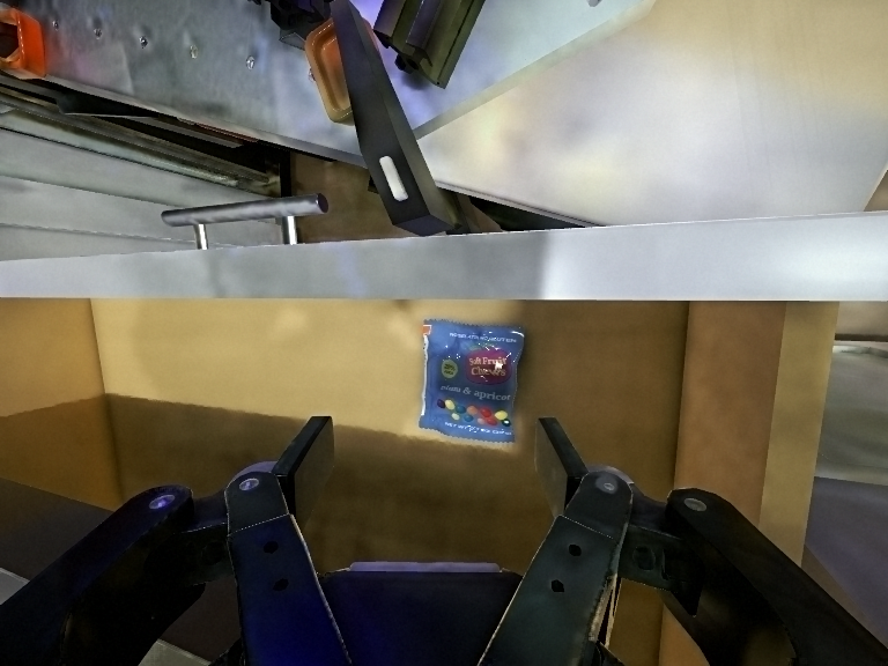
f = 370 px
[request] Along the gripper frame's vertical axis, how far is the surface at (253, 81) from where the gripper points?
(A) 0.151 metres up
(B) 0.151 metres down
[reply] A
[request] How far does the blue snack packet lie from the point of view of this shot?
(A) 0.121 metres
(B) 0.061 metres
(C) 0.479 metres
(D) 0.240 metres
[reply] D
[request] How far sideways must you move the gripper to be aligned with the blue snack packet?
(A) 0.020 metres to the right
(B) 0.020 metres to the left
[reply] A
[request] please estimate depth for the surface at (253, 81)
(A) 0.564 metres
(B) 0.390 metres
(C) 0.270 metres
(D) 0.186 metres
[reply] D
